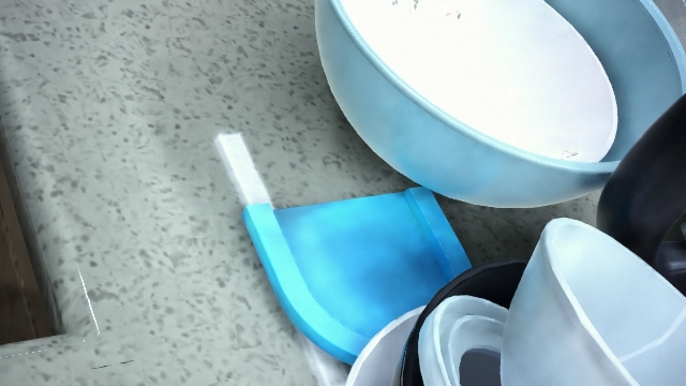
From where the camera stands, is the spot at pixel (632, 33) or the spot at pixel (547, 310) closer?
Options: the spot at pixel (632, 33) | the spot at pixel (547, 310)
the spot at pixel (547, 310)

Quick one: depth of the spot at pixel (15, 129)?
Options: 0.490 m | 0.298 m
0.490 m

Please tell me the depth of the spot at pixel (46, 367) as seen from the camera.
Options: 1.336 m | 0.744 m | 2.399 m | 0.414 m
0.414 m

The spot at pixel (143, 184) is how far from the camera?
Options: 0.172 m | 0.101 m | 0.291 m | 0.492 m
0.492 m

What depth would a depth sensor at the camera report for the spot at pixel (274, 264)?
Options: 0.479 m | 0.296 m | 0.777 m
0.479 m

